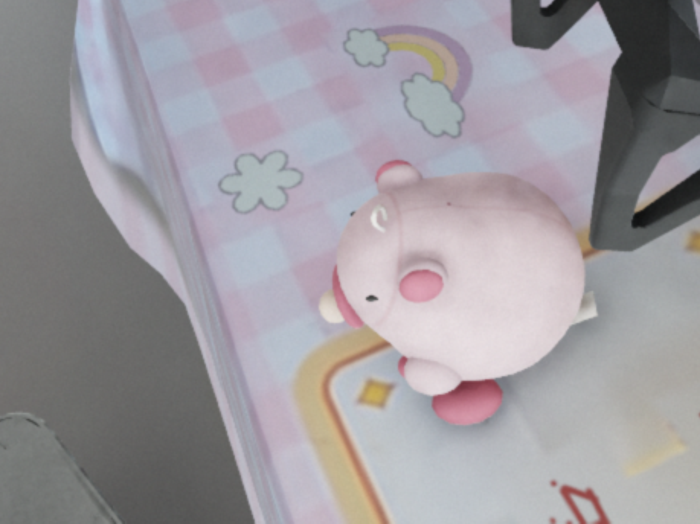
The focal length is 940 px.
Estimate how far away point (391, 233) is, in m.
0.310
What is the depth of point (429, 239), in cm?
30.7
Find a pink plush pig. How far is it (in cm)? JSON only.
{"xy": [459, 244], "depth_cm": 30.9}
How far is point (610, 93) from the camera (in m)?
0.228
